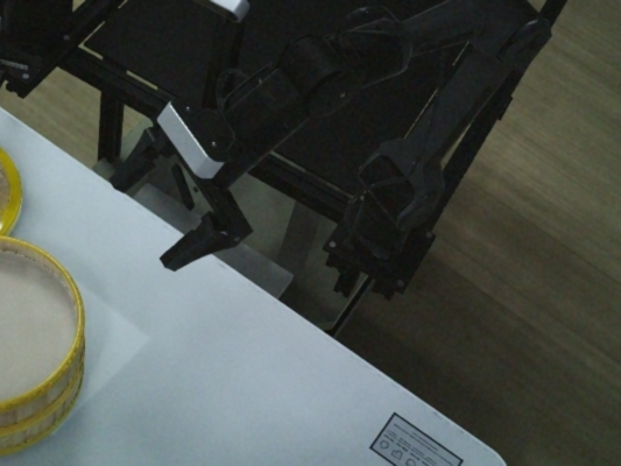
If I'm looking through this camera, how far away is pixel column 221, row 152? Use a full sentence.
The estimated depth of pixel column 221, row 152 from the camera is 37.3 inches.
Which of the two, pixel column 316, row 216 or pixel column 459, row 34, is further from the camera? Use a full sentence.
Looking at pixel column 316, row 216 and pixel column 459, row 34, the one further back is pixel column 316, row 216.
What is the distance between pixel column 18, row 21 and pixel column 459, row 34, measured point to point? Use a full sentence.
In the real scene, pixel column 18, row 21 and pixel column 459, row 34 are separated by 27.1 inches, point to point.
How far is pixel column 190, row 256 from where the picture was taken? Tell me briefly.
Pixel column 190, row 256 is at a depth of 40.3 inches.
